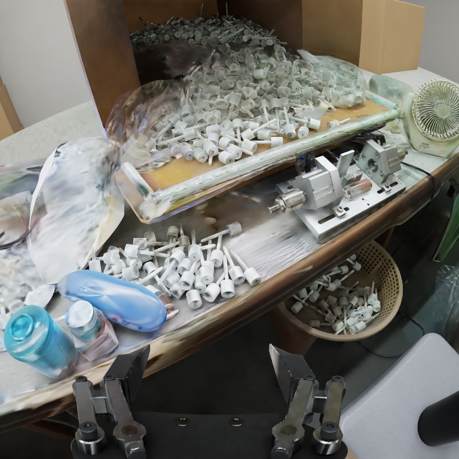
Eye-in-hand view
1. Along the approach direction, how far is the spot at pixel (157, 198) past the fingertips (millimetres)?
About 243mm.
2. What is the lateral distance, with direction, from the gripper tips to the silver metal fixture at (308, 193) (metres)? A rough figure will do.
Right by 0.16m.
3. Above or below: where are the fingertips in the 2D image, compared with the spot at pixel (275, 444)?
Above.
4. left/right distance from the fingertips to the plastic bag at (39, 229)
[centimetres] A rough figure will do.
Left by 30cm.
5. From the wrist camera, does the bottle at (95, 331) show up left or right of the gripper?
Left.
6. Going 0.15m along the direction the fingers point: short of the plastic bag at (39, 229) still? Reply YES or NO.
YES.
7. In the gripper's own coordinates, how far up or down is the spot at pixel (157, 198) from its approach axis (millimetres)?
Up by 116mm.
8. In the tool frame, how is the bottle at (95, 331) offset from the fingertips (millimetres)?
Left by 144mm, down by 56mm, forward by 149mm.
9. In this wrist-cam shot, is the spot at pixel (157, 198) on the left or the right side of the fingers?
Left.
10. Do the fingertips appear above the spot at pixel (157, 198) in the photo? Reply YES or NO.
NO.
